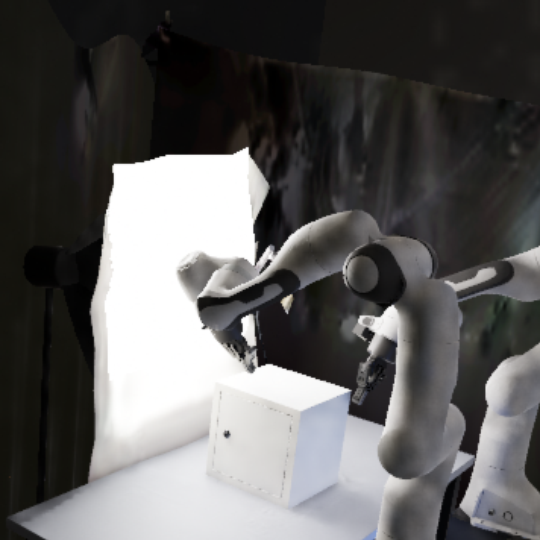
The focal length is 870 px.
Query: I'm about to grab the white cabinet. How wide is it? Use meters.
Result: 0.33
